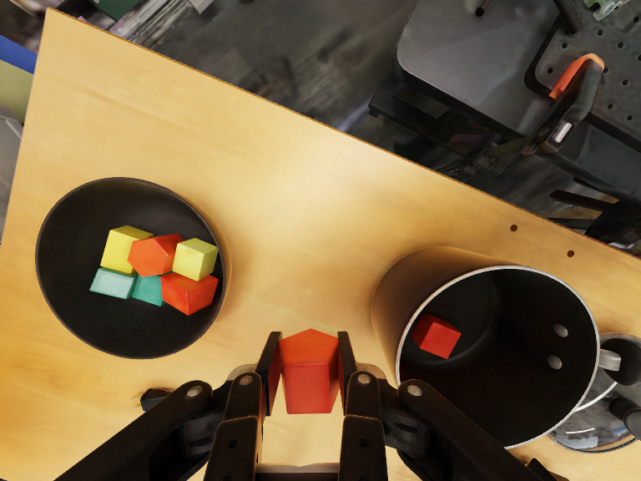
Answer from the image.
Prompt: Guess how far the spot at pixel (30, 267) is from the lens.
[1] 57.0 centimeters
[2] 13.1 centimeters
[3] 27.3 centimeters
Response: 3

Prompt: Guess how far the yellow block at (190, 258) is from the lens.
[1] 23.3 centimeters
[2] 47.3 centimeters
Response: 1

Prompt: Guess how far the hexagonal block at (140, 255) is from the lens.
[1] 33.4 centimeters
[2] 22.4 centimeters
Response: 2

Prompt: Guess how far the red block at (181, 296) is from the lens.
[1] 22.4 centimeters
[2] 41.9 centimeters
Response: 1

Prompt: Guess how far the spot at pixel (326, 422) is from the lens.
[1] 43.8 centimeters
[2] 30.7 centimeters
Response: 2

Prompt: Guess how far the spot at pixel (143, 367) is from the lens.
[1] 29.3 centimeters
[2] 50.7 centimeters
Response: 1

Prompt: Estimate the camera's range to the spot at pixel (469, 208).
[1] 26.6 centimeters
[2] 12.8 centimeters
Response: 1

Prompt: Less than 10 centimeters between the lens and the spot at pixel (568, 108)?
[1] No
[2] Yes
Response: 1

